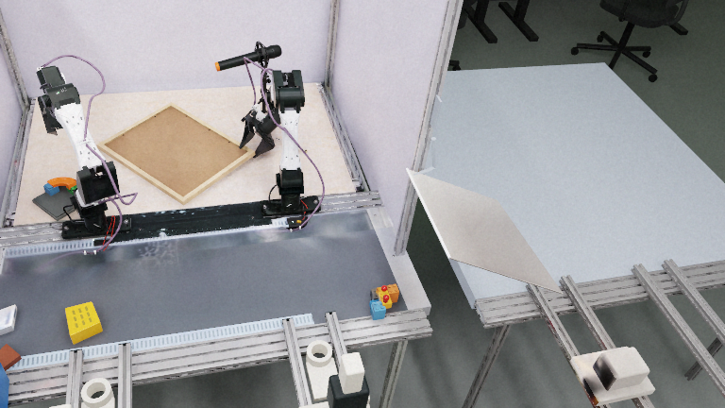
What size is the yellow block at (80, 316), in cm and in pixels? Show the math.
Real size ≈ 9.6 cm
Edges: (77, 305), (88, 337)
Size in the image = √((88 − 77)² + (337 − 305)²) = 34 px
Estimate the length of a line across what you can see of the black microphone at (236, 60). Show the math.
Real size ≈ 15.7 cm
Edges: (215, 67), (257, 55)
Size in the image = √((257 − 215)² + (67 − 55)²) = 44 px
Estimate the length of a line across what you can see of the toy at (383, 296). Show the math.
Real size ≈ 8.0 cm
Edges: (382, 285), (385, 312)
Size in the image = √((385 − 382)² + (312 − 285)²) = 27 px
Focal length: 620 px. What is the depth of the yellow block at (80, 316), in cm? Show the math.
Distance from the camera = focal length × real size ÷ size in the image = 620 × 9.6 ÷ 34 = 175.1 cm
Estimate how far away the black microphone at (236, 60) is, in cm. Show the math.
Distance from the camera = focal length × real size ÷ size in the image = 620 × 15.7 ÷ 44 = 221.2 cm
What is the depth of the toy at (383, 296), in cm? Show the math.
Distance from the camera = focal length × real size ÷ size in the image = 620 × 8.0 ÷ 27 = 183.7 cm
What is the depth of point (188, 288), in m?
1.806
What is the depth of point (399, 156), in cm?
195.1
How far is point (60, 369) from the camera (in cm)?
157.8
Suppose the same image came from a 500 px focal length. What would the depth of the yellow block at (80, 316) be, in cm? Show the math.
Distance from the camera = focal length × real size ÷ size in the image = 500 × 9.6 ÷ 34 = 141.2 cm
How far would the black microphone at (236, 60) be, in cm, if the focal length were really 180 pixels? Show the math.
Distance from the camera = focal length × real size ÷ size in the image = 180 × 15.7 ÷ 44 = 64.2 cm
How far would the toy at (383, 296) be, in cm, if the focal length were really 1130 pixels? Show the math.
Distance from the camera = focal length × real size ÷ size in the image = 1130 × 8.0 ÷ 27 = 334.8 cm
